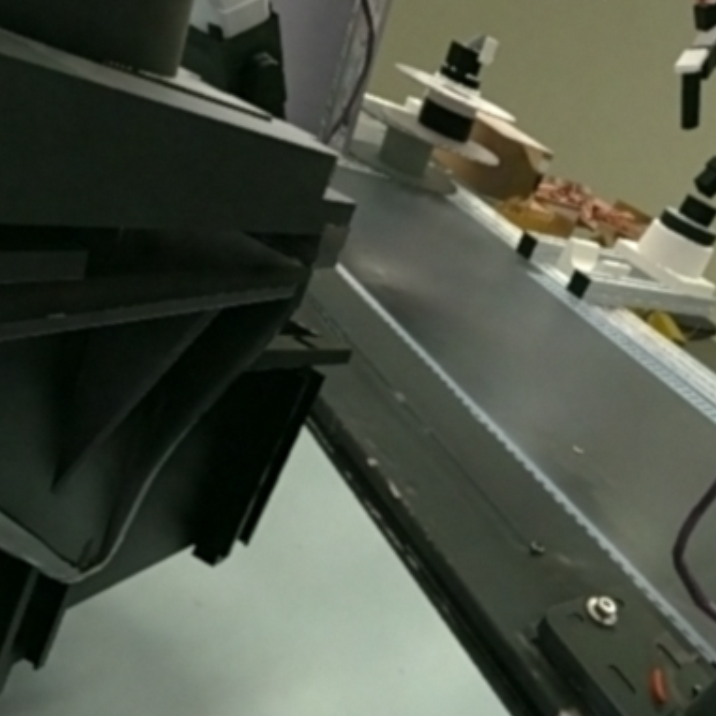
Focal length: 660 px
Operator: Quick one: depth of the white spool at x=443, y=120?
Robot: 106.3 centimetres
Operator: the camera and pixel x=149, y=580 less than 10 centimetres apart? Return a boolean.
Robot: false
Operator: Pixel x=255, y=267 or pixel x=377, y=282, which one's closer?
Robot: pixel x=255, y=267
